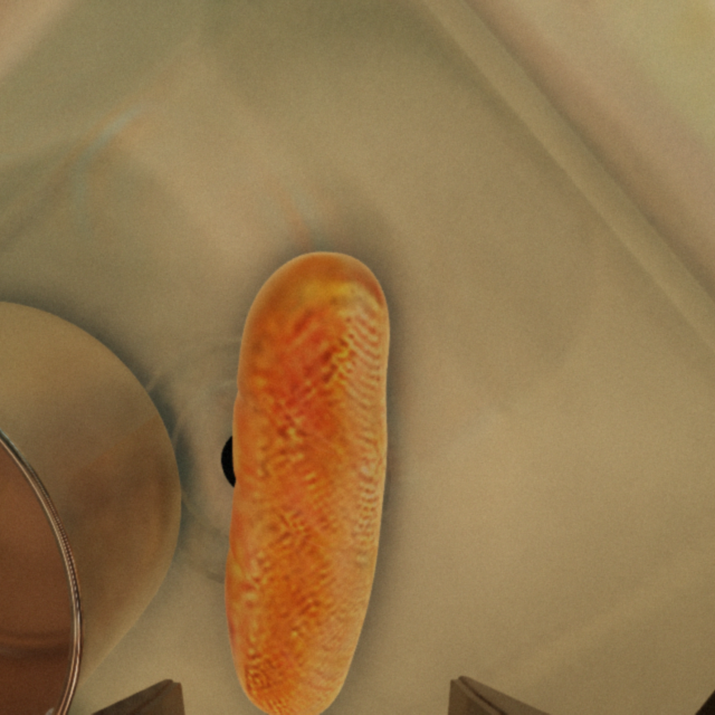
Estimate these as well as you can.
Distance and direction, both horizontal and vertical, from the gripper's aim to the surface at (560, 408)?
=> Right by 5.3 centimeters / up by 0.5 centimeters.
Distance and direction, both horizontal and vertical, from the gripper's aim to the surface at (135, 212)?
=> Left by 4.0 centimeters / up by 3.4 centimeters.
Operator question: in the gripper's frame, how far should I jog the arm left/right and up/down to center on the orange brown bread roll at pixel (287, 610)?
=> Left by 0.5 centimeters / down by 2.8 centimeters.
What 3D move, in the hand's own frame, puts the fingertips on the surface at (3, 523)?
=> Left by 7.6 centimeters / down by 3.9 centimeters / forward by 8.6 centimeters.
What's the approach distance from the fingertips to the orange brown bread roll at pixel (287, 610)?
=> ~4.6 centimeters.
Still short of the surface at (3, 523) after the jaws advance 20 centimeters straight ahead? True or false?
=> False.
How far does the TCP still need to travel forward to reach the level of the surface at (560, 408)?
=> ~7.4 centimeters.
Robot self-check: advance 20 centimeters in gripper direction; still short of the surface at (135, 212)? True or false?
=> False.
